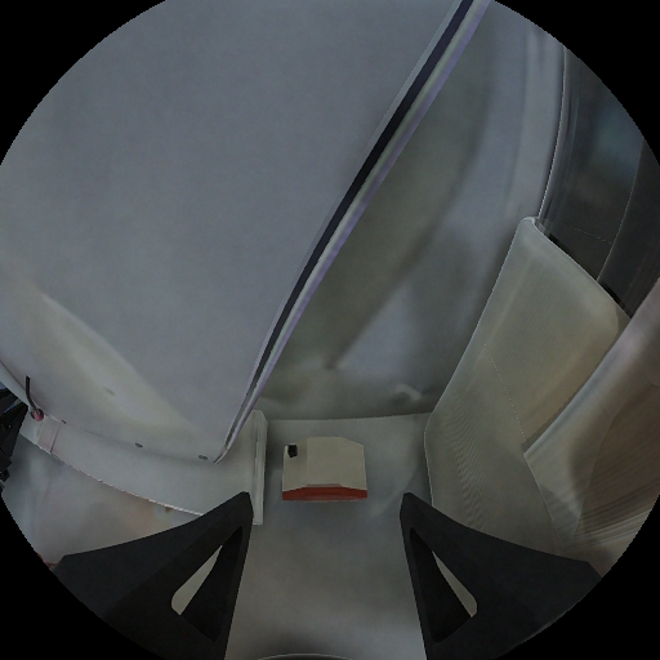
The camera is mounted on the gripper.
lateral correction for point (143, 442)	Left
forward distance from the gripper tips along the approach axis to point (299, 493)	11 millimetres
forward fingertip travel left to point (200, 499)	26 millimetres
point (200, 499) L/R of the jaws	Left
